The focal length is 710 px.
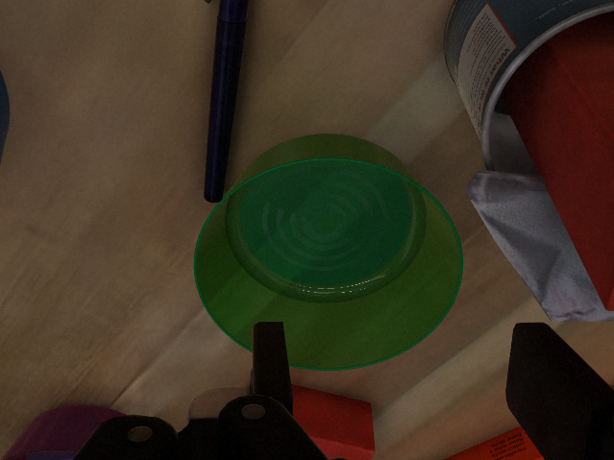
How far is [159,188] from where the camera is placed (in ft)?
1.142

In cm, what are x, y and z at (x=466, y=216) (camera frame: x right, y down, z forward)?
(7.8, -0.6, 35.7)

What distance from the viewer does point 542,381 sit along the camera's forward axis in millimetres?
151

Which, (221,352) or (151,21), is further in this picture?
(221,352)

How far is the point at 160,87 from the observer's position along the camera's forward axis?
318mm

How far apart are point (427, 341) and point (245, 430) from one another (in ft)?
0.997

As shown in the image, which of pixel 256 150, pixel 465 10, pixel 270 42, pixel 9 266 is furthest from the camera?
pixel 9 266

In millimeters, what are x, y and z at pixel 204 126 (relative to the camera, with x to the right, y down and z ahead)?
(-48, -49, 329)

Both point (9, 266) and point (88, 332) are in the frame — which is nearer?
point (9, 266)

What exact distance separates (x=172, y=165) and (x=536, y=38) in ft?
0.600

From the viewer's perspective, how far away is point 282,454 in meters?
0.105

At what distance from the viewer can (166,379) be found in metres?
0.424

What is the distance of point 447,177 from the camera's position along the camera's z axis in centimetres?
34.4

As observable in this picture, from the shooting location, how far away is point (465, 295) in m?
0.385

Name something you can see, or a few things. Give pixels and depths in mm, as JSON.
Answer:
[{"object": "dark purple pen", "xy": [215, 169], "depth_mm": 330}, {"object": "green bowl", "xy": [353, 299], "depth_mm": 378}]

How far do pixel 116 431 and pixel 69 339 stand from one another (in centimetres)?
31.8

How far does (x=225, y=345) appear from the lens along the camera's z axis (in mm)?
407

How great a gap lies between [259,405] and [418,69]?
8.94 inches
